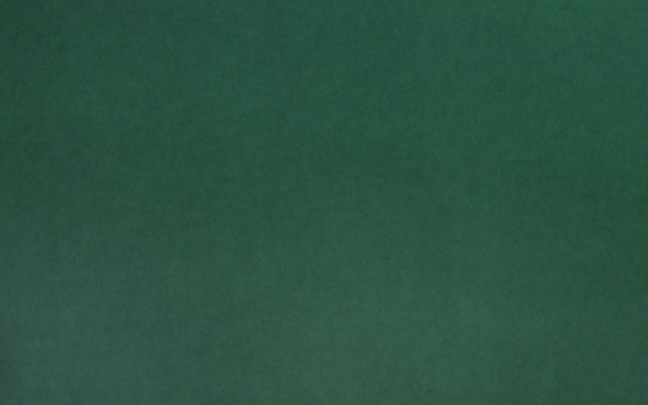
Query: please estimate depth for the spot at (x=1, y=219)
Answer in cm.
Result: The spot at (x=1, y=219) sits about 15.9 cm away.
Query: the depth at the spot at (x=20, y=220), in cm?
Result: The spot at (x=20, y=220) sits about 15.9 cm away.
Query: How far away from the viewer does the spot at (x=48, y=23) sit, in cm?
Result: Roughly 16.3 cm.
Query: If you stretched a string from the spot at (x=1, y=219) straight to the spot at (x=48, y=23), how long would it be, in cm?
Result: Approximately 3.4 cm.
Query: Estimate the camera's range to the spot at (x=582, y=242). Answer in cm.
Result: Close to 15.2 cm.
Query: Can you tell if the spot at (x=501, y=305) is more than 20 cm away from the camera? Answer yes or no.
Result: No.
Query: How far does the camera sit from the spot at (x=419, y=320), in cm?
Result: The spot at (x=419, y=320) sits about 15.2 cm away.
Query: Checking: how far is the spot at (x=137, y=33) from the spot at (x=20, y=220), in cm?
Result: Looks like 3.6 cm.
